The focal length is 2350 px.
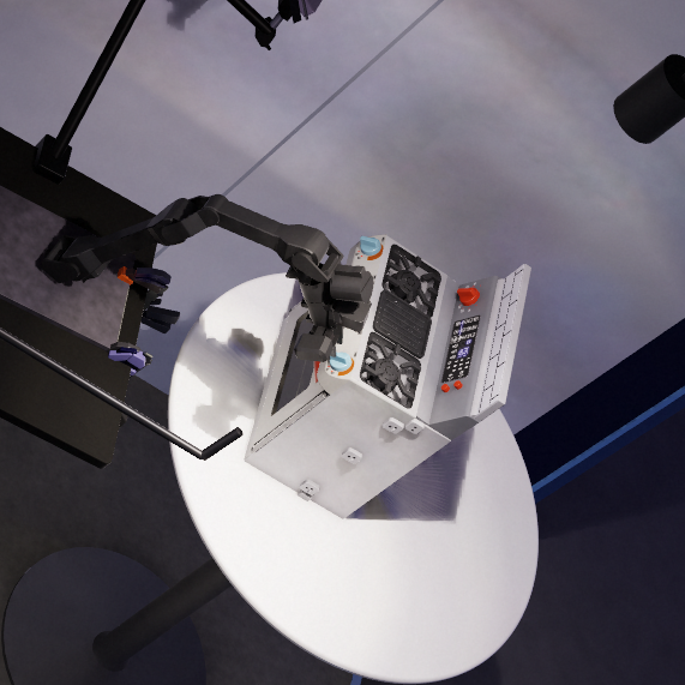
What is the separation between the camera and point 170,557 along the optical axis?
225.38 inches

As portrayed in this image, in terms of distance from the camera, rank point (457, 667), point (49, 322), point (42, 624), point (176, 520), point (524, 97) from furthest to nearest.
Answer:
point (176, 520) > point (42, 624) > point (524, 97) > point (457, 667) > point (49, 322)

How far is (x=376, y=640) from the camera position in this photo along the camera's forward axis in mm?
4560

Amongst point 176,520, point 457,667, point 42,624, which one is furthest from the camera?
point 176,520

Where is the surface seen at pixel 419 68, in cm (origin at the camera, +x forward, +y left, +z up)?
(496.2, -16.2, 57.9)

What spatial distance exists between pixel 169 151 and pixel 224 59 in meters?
0.334

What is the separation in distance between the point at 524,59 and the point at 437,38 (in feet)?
0.615

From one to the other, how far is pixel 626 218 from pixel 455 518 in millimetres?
816

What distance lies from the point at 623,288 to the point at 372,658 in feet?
4.030

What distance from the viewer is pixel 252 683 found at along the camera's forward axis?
5.692 meters

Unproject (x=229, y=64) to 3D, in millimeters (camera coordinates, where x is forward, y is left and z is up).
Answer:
(5064, 243, 601)

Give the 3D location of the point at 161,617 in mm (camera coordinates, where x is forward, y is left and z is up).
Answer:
(5244, 405, -614)

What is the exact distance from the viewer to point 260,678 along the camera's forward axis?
5713mm

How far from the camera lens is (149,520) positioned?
5.739m

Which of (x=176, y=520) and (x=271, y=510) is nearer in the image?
(x=271, y=510)

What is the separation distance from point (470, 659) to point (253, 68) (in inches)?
53.38

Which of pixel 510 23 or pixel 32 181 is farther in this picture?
pixel 510 23

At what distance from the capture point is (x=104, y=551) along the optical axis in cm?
560.1

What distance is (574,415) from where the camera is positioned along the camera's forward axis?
18.683ft

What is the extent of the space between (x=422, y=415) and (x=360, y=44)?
951 mm

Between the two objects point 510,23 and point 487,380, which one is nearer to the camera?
point 487,380

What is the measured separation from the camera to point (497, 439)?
5.021 metres

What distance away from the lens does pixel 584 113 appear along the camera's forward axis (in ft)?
16.270
